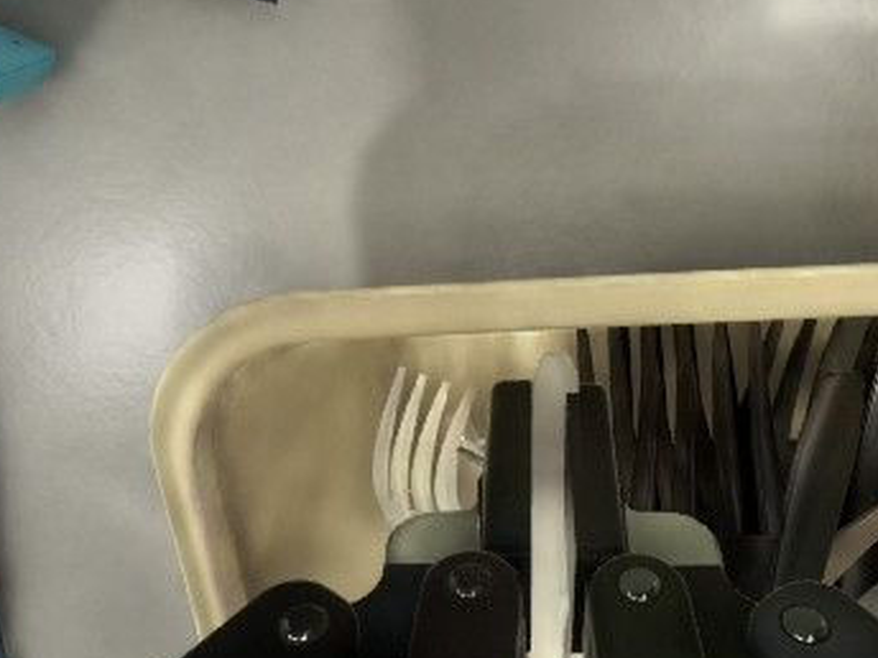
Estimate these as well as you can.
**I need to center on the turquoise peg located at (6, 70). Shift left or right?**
Left.

